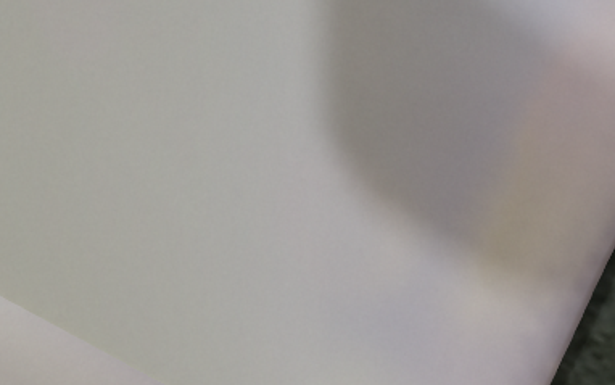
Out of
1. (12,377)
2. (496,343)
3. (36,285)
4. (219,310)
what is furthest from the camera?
(12,377)

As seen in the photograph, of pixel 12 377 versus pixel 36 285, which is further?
pixel 12 377

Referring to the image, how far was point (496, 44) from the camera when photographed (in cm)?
14.4

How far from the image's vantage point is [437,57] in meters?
0.150

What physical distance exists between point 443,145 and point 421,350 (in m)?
0.038

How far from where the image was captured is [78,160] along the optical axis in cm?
20.0

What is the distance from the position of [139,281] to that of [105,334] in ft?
0.069

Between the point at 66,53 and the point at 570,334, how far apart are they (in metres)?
0.074

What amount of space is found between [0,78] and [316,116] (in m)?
0.054

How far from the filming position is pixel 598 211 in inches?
6.18

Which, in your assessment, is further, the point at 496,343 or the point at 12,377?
the point at 12,377

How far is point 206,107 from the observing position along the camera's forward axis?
17.6 centimetres

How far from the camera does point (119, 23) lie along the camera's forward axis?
174mm

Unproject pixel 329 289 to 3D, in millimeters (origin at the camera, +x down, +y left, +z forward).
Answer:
(13, -3, 187)

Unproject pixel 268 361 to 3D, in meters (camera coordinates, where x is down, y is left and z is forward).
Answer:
(0.025, 0.006, 0.208)

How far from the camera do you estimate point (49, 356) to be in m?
0.270

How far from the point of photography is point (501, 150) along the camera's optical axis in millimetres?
154

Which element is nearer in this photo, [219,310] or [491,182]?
[491,182]

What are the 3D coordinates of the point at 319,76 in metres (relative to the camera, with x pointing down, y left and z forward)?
(-0.013, -0.001, 0.162)

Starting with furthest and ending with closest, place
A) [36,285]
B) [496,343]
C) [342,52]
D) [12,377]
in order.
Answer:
[12,377] → [36,285] → [496,343] → [342,52]

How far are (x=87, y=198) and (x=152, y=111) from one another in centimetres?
2.8

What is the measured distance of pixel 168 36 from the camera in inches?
6.74

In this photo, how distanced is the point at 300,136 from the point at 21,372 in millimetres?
132
